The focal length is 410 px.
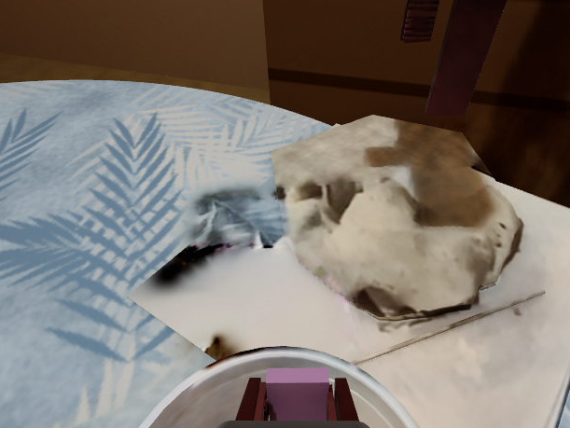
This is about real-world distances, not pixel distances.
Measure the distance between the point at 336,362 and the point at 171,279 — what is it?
203 mm

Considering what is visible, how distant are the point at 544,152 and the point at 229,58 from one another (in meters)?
1.390

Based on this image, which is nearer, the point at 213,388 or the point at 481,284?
the point at 213,388

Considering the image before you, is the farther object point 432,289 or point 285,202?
point 285,202

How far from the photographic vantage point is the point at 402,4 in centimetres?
77.2

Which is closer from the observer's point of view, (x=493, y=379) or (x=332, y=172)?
(x=493, y=379)

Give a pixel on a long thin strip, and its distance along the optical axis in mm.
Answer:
[521,299], 304 mm

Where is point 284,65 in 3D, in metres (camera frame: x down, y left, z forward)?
(-0.331, 0.001, 0.928)

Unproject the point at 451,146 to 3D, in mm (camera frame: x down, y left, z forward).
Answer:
(-69, -172, 422)

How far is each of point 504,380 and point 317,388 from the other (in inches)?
7.94

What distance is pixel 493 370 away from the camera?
27.3cm

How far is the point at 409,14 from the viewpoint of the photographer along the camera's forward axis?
0.956ft

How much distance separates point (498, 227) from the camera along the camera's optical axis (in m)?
0.347

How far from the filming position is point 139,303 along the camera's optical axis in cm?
32.2

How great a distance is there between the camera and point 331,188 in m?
0.382

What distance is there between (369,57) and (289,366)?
808mm

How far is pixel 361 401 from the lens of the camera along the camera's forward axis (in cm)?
17.0

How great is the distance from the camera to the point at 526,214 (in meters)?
0.369
